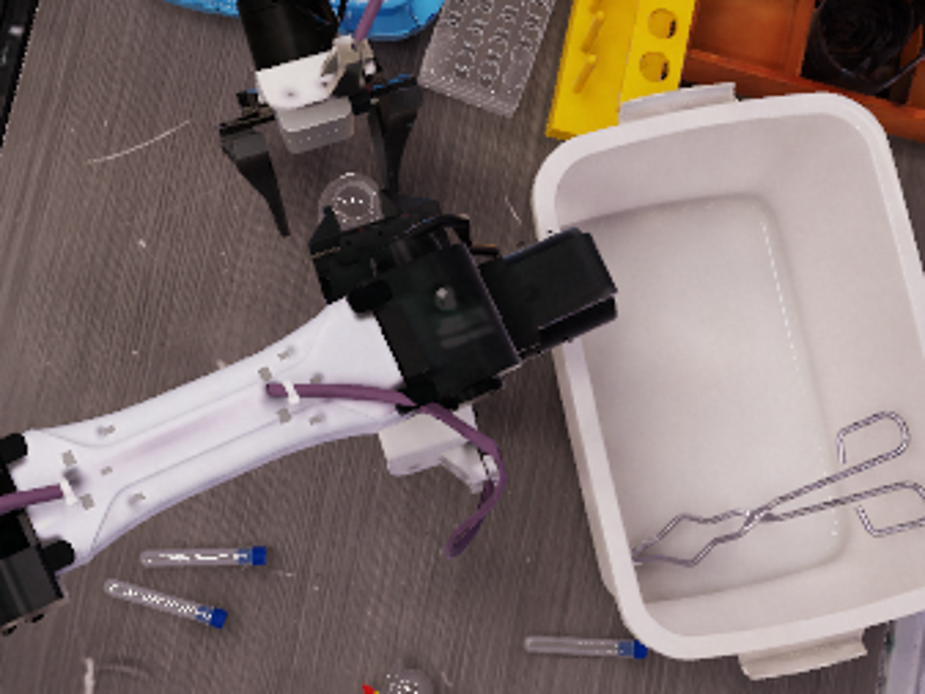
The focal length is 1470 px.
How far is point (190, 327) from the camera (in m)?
1.06
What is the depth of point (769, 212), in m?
1.10
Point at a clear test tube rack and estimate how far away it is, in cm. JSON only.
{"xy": [465, 17], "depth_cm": 107.4}
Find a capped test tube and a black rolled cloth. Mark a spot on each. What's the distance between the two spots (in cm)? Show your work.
Capped test tube: at (591, 648), depth ≈ 104.0 cm
Black rolled cloth: at (863, 20), depth ≈ 108.6 cm
Gap in the image plane ≈ 49.8 cm
Depth gap = 108.6 - 104.0 = 4.6 cm
Total distance = √(gap in the image plane² + depth gap²) = √(49.8² + 4.6²) = 50.0 cm
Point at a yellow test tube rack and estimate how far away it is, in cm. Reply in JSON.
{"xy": [602, 56], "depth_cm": 110.1}
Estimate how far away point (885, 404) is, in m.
0.98
